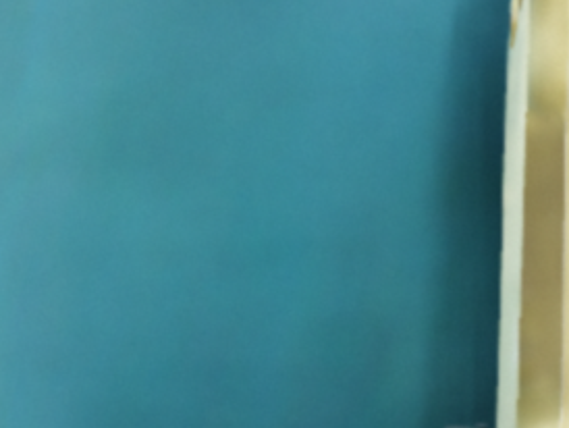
Query: Depth reading at point (x=447, y=285)? Tell me briefly.
Result: Around 13.4 cm.
Query: Is point (x=358, y=23) out past 20 cm from the camera? (yes/no)
Result: no
Query: Find the distance between point (x=408, y=246) and the camera. Tell me briefly.
Result: About 13.5 cm from the camera.
Query: What's the depth to point (x=133, y=136)? Tell me briefly.
Result: Depth: 13.8 cm.
Query: How far back from the lens is point (x=40, y=339)? Tell me briefly.
Result: 13.2 cm.
Query: How far off is point (x=401, y=312) from whoever took this picture? Answer in a sentence.
Result: It's roughly 13.3 cm from the lens.
Query: camera to point (x=414, y=269) distance pls
Answer in a sentence.
Result: I'd estimate 13.5 cm.
